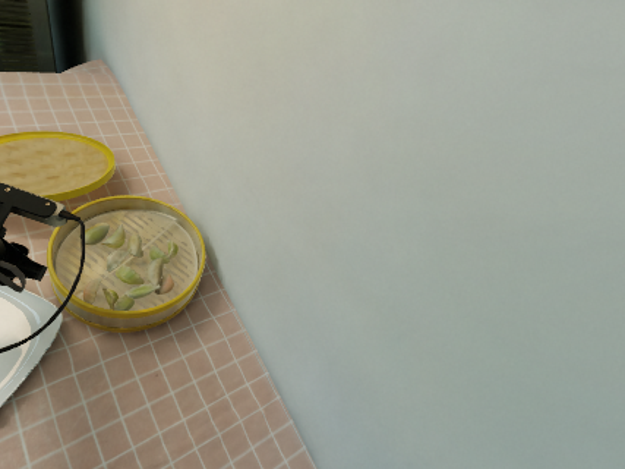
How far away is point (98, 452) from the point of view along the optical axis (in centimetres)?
54.2

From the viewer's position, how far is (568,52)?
23.6 cm

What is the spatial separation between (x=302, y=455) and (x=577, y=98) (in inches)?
25.54

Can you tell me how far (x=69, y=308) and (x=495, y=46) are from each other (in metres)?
0.69

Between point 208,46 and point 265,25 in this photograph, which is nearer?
point 265,25

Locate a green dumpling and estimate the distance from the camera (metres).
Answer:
(135,279), 0.665 metres

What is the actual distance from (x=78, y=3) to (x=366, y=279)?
1311mm

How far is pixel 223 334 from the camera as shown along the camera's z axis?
71.4 centimetres

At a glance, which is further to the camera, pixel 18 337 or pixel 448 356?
pixel 18 337

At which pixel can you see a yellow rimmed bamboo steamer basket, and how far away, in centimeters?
(164, 311), 64.9 centimeters

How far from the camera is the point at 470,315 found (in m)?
0.34

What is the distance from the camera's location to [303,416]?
25.05 inches

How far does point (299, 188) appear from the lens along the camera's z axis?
0.49 m

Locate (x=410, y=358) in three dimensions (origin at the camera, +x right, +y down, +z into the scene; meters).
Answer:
(0.108, 0.136, 0.407)

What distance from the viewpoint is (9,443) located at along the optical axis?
0.51 meters

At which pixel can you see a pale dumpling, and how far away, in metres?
(157, 266), 0.688 metres

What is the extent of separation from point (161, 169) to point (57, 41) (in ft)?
3.81

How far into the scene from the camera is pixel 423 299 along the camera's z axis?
374mm

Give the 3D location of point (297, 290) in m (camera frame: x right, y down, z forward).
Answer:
(-0.022, 0.084, 0.555)

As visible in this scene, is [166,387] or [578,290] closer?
[578,290]
